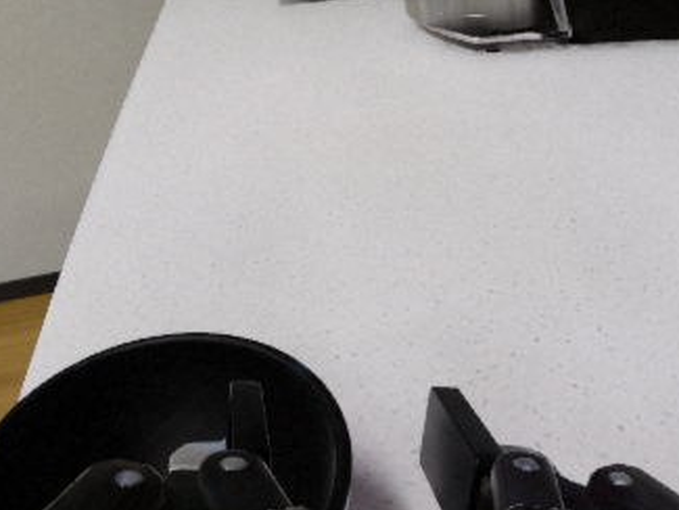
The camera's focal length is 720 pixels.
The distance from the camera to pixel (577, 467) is 25.1 cm.
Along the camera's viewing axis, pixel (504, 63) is 58.7 cm out.
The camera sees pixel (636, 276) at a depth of 33.8 cm.
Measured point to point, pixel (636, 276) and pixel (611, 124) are 17.7 cm apart.
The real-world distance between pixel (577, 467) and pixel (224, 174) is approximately 30.8 cm.
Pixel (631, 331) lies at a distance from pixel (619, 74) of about 31.9 cm.
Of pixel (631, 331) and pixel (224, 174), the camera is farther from pixel (224, 174).
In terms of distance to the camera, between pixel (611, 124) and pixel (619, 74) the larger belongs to pixel (619, 74).
